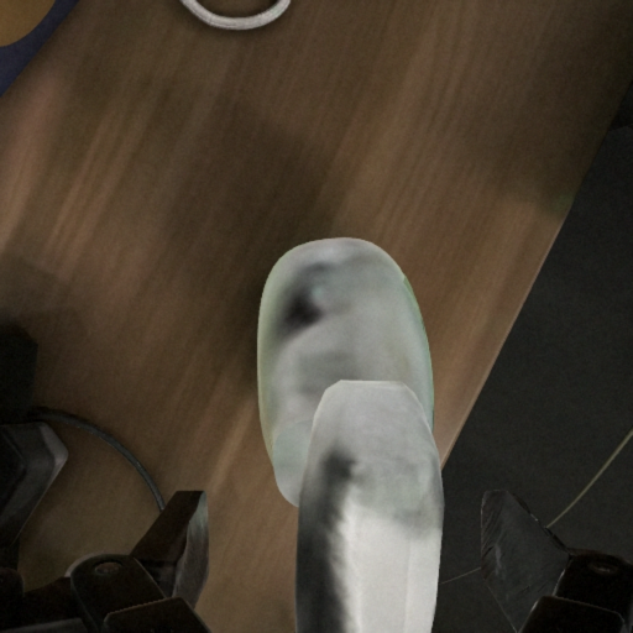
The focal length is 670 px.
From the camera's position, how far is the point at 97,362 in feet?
1.299

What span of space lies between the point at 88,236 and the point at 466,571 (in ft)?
2.883

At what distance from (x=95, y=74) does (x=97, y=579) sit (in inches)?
13.03

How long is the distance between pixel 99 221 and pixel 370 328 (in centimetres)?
21.3

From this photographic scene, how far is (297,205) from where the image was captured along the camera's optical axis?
38.5cm

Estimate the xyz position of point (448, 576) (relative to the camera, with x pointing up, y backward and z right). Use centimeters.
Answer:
(-40.7, -105.1, 20.6)

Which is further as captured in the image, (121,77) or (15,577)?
(121,77)

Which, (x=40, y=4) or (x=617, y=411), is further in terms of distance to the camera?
(x=617, y=411)

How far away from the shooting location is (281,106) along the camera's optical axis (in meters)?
0.379

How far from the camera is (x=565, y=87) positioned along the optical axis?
1.242 feet

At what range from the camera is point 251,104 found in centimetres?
37.8

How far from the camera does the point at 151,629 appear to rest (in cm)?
9.0

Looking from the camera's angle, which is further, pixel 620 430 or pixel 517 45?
pixel 620 430

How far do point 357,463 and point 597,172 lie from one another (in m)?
0.956

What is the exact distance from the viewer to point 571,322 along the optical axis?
1.002 m

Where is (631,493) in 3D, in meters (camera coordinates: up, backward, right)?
(-0.274, -1.036, 0.486)

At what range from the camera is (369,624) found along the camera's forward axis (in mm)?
142
